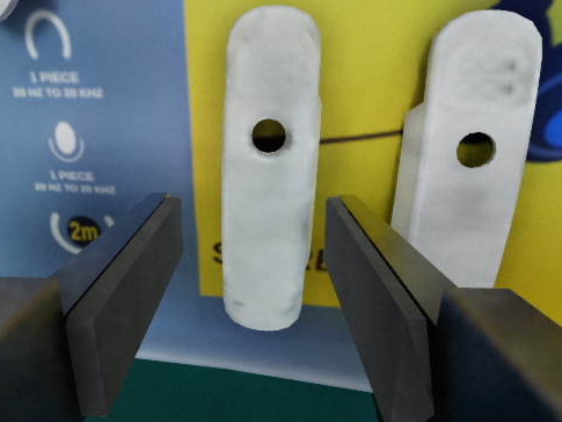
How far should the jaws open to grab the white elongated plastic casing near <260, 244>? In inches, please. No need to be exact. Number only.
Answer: 1
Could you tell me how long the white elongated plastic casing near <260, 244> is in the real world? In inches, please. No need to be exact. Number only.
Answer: 4
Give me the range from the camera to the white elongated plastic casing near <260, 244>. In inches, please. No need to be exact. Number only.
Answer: 4
